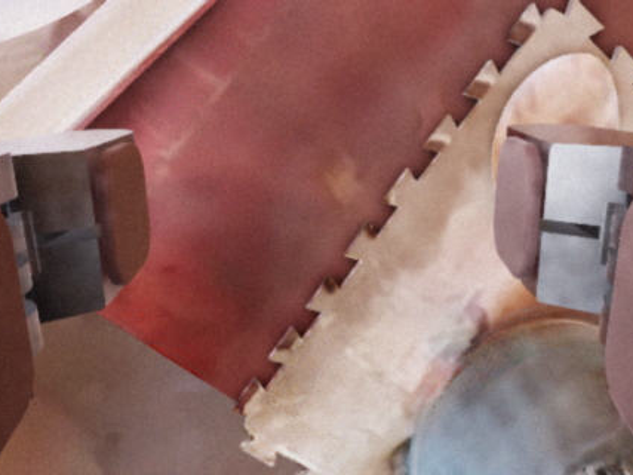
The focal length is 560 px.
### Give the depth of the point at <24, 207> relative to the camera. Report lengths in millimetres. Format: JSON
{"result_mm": 106}

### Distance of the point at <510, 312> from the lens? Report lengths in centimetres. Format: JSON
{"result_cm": 59.5}

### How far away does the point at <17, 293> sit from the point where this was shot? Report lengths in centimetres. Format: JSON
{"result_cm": 7.8}

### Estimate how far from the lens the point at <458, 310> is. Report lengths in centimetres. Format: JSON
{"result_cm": 58.5}

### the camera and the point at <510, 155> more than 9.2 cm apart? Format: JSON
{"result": true}

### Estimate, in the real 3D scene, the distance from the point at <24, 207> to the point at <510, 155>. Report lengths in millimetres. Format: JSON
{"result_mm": 102}

